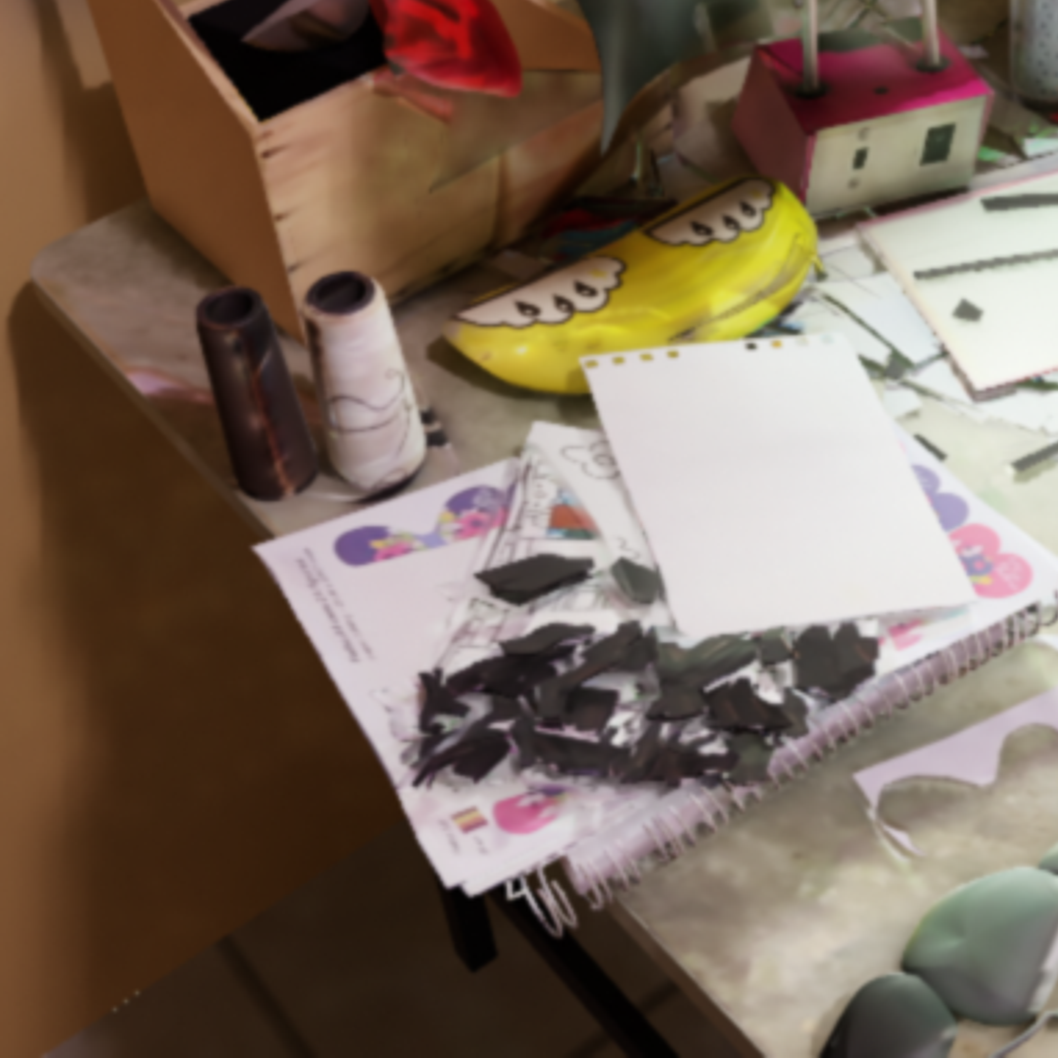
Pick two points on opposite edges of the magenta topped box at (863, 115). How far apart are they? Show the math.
Actual size ≈ 11.2 cm
Opposite edges: (843, 28), (885, 204)
Apparent size = √((885 − 843)² + (204 − 28)²) = 181 px
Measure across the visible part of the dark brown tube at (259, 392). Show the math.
Actual size ≈ 3.9 cm
Opposite edges: (216, 404), (293, 383)
Apparent size = √((293 − 216)² + (404 − 383)²) = 80 px
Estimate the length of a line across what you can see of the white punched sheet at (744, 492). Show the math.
Actual size ≈ 13.7 cm
Opposite edges: (642, 530), (897, 437)
Apparent size = √((897 − 642)² + (530 − 437)²) = 271 px
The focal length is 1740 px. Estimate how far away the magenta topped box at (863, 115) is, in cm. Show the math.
Distance from the camera = focal length × actual size / apparent size = 1740 × 11.2 / 181 = 107.7 cm
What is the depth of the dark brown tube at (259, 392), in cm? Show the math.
Distance from the camera = focal length × actual size / apparent size = 1740 × 3.9 / 80 = 84.8 cm
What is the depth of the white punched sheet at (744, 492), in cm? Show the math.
Distance from the camera = focal length × actual size / apparent size = 1740 × 13.7 / 271 = 88.0 cm
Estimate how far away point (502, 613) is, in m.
0.789
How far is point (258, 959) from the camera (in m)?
1.639
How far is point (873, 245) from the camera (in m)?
0.989
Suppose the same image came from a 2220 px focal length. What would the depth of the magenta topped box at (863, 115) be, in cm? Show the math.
Distance from the camera = focal length × actual size / apparent size = 2220 × 11.2 / 181 = 137.4 cm
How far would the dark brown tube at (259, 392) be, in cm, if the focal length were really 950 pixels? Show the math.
Distance from the camera = focal length × actual size / apparent size = 950 × 3.9 / 80 = 46.3 cm
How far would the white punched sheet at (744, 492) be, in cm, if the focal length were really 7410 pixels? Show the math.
Distance from the camera = focal length × actual size / apparent size = 7410 × 13.7 / 271 = 374.6 cm
